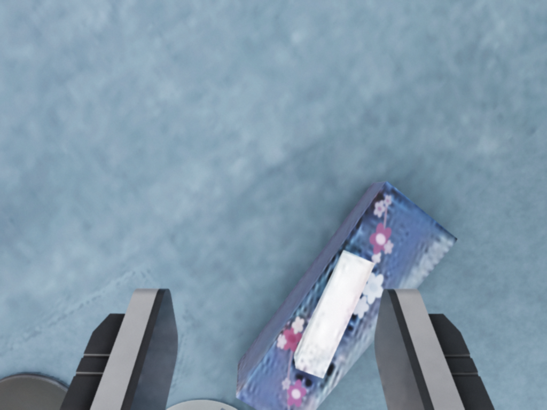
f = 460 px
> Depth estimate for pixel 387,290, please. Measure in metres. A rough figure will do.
Roughly 0.10 metres.
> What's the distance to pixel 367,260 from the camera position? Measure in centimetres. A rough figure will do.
Roughly 27 centimetres.
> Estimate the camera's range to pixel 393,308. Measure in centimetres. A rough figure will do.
Roughly 9 centimetres.
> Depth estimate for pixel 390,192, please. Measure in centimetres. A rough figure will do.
Roughly 26 centimetres.
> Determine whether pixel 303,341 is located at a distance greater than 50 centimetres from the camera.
No.
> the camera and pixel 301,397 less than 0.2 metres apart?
No.
